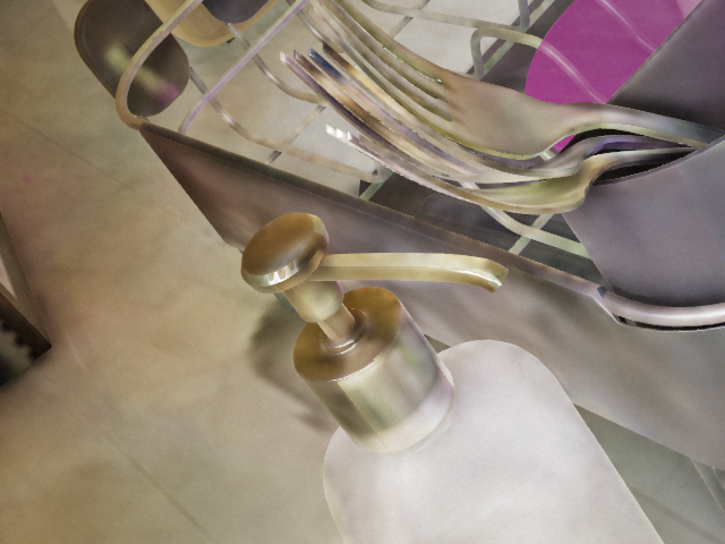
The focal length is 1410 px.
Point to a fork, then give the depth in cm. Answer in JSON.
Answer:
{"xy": [448, 153], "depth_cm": 31.0}

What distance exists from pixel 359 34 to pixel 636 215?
0.257ft

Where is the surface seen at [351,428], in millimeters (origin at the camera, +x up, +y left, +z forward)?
(-36, 2, 321)

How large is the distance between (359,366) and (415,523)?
4.1 cm

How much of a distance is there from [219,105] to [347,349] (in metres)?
0.352

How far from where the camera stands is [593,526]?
0.324 metres

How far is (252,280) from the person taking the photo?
0.974 ft

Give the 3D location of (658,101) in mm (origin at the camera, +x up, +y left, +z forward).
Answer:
(44, -76, 361)

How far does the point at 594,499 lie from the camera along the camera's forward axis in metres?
0.323

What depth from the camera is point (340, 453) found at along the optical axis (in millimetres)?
347

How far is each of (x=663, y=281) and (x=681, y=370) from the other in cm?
2.4

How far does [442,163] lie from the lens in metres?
0.321

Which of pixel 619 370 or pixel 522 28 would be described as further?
pixel 522 28

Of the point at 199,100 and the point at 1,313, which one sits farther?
the point at 1,313

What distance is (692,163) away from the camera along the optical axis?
0.319 metres

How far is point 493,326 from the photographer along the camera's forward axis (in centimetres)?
42.6

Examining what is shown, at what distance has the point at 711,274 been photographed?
342 mm

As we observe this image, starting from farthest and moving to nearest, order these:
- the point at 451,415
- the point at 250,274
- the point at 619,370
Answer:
the point at 619,370 → the point at 451,415 → the point at 250,274

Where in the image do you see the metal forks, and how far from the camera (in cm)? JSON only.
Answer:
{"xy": [449, 96], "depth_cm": 33.6}
